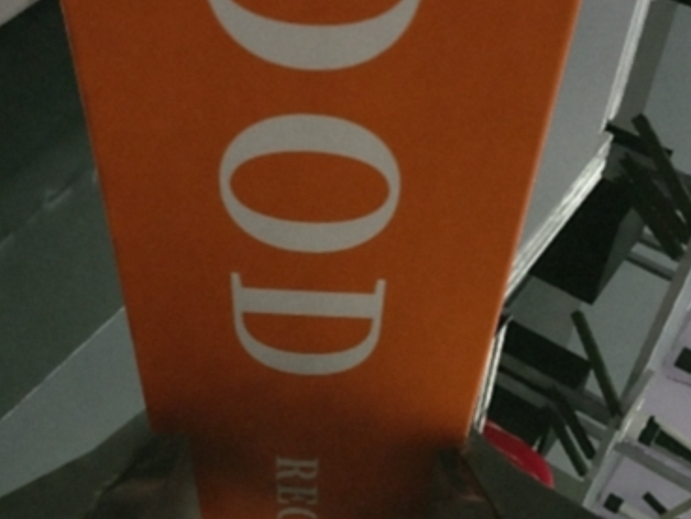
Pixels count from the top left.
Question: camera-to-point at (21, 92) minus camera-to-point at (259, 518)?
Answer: 139 mm

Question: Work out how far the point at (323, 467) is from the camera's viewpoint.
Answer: 119 mm

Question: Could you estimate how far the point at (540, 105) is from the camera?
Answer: 77 mm

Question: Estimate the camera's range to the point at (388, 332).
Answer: 98 mm

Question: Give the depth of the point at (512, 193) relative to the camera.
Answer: 84 mm

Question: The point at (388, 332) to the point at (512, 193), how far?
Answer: 22 mm

